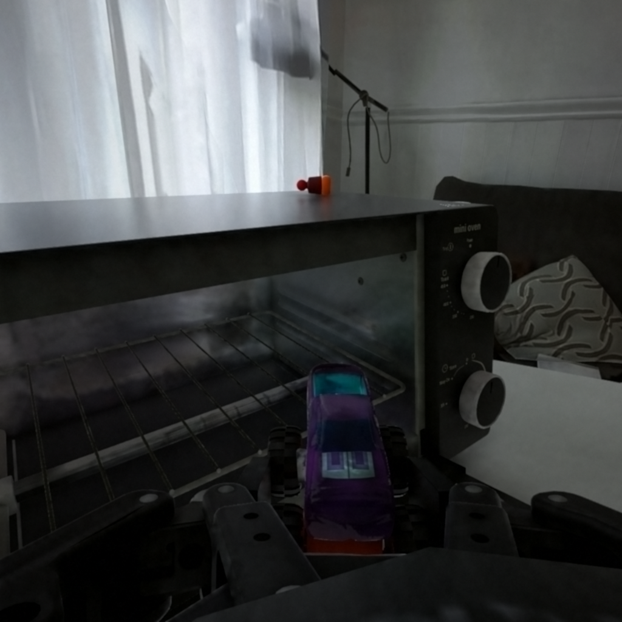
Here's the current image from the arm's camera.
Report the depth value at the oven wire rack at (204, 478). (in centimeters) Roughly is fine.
~20 centimeters
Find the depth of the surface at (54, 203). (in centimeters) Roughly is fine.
~28 centimeters
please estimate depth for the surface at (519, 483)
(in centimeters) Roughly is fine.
~31 centimeters
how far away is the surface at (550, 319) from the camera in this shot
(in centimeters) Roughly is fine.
~115 centimeters
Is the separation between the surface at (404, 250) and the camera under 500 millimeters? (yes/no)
yes
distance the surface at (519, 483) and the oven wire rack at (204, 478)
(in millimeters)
~247 millimeters
